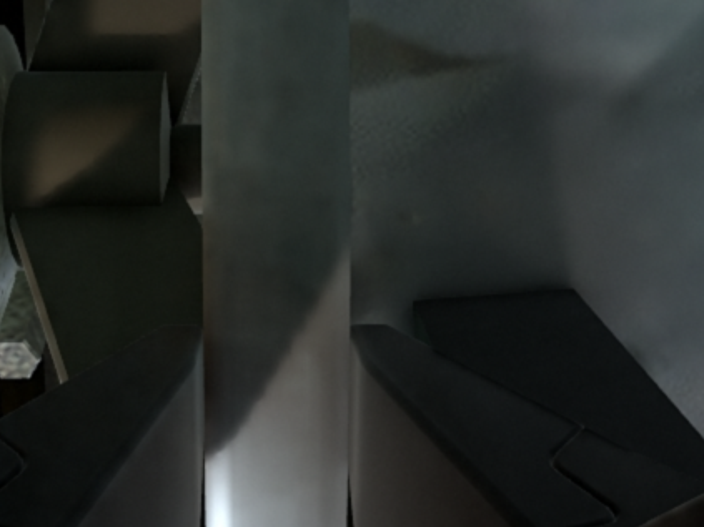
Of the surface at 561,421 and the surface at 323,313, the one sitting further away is the surface at 323,313.
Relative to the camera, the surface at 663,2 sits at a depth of 0.88 m.
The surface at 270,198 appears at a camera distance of 0.10 m.
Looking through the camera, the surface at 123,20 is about 0.22 m away.
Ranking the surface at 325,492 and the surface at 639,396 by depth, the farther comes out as the surface at 639,396.
